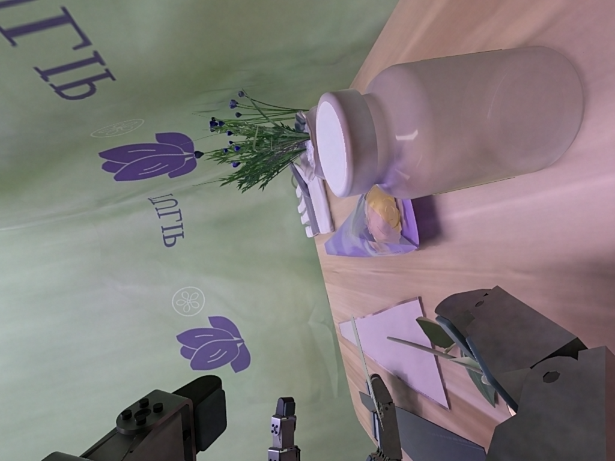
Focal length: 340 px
Calculate the distance from the pale pink bouquet sleeve at pixel (369, 341) to the yellow rose at pixel (441, 340). Don't use digits.

Two hundred ninety-four millimetres.

Is it more than 1000 millimetres from the camera to the purple bouquet sleeve at pixel (349, 239)? Answer yes or no.

No.

nearer the camera? the pale pink bouquet sleeve at pixel (369, 341) or the point at (517, 404)

The point at (517, 404).

The flower pot at pixel (280, 134) from the purple bouquet sleeve at pixel (349, 239), distance? Don't use digits.

One hundred eighty-two millimetres.

Report the depth value at the flower pot at pixel (280, 134). Don't use digits.

Four hundred millimetres.

I want to know how far the translucent jar at pixel (473, 144) is from the camera. Don't use digits.

One hundred forty-five millimetres.

Estimate the camera's range to the yellow rose at pixel (441, 340). Don't use digits.

Two hundred seventy-nine millimetres.

Which sits further from the lens, the point at (412, 13) or the point at (333, 116)?

The point at (412, 13).

